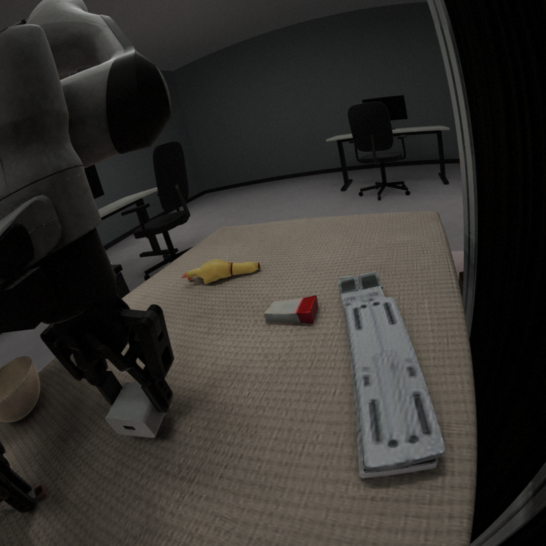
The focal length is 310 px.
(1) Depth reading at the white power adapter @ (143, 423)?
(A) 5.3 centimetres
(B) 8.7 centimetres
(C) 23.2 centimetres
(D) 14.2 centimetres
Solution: (C) 23.2 centimetres
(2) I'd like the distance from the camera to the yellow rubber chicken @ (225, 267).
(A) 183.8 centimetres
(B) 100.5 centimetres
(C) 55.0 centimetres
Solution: (C) 55.0 centimetres
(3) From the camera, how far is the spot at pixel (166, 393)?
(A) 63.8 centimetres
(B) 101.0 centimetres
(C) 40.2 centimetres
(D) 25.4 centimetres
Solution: (D) 25.4 centimetres
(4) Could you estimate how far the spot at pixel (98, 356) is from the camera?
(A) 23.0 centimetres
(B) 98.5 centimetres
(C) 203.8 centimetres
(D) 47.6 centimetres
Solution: (A) 23.0 centimetres
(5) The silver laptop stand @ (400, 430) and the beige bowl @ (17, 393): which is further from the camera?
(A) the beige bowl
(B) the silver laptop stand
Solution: (A) the beige bowl
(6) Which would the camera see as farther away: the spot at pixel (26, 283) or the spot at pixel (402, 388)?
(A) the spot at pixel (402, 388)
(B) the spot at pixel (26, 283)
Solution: (A) the spot at pixel (402, 388)
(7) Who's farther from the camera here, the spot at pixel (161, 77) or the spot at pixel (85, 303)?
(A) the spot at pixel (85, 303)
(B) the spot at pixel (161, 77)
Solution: (B) the spot at pixel (161, 77)
